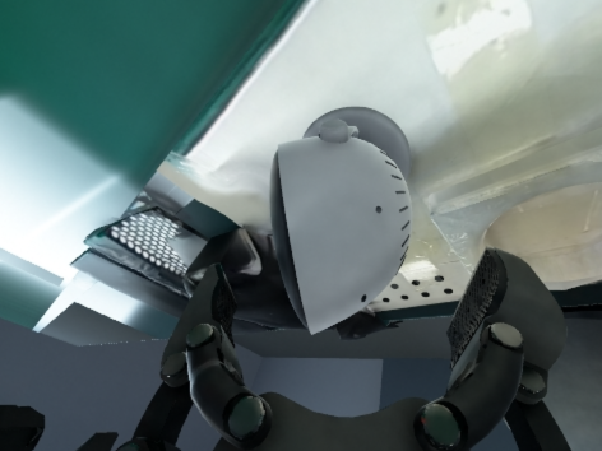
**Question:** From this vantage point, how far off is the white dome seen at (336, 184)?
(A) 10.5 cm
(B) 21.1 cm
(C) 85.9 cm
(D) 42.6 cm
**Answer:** (A)

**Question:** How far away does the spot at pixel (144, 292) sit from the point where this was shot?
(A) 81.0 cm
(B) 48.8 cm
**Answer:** (B)

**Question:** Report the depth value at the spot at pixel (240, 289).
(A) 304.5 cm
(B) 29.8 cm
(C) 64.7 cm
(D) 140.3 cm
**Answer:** (B)

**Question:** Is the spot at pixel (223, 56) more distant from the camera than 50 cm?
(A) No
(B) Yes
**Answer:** (A)

